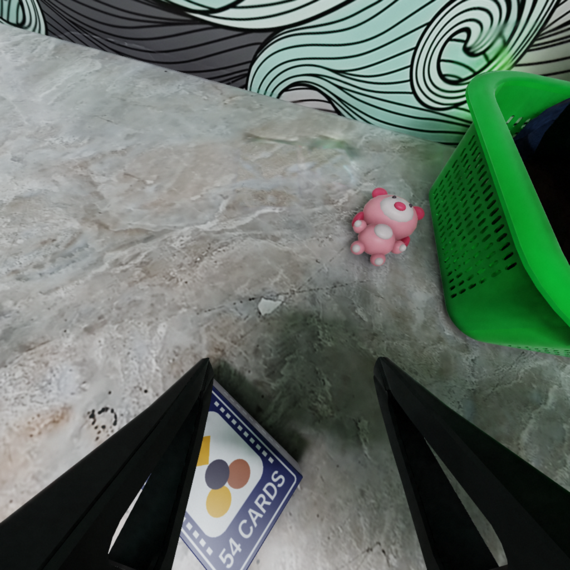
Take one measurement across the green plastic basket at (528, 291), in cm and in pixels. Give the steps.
True size ≈ 22.5 cm
Edges: (499, 70), (499, 344)
Apparent size = 344 - 70 = 274 px
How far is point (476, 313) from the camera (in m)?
0.158
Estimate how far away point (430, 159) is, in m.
0.278
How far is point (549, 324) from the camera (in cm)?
11.8
